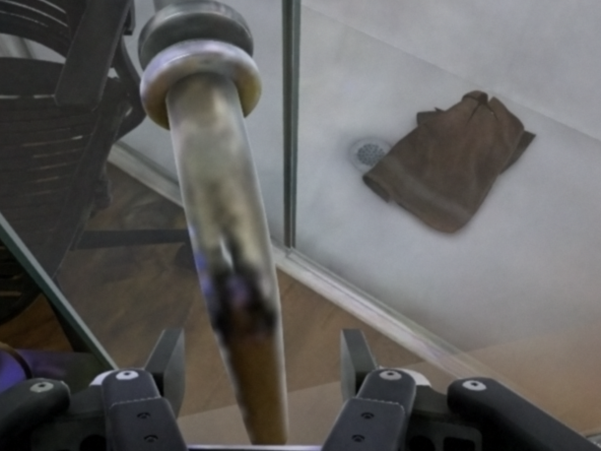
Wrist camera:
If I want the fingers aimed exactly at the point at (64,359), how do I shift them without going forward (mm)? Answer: left 178 millimeters, down 126 millimeters
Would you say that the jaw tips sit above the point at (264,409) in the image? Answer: yes
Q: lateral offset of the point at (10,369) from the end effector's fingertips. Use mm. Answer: left 223 millimeters
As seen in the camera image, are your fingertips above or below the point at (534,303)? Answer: below
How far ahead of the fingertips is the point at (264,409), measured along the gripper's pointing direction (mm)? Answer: 13 millimeters
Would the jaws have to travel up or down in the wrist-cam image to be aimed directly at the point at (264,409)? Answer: down
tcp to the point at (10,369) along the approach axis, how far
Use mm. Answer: 316 millimeters
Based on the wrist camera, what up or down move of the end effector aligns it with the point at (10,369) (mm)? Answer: down 133 millimeters
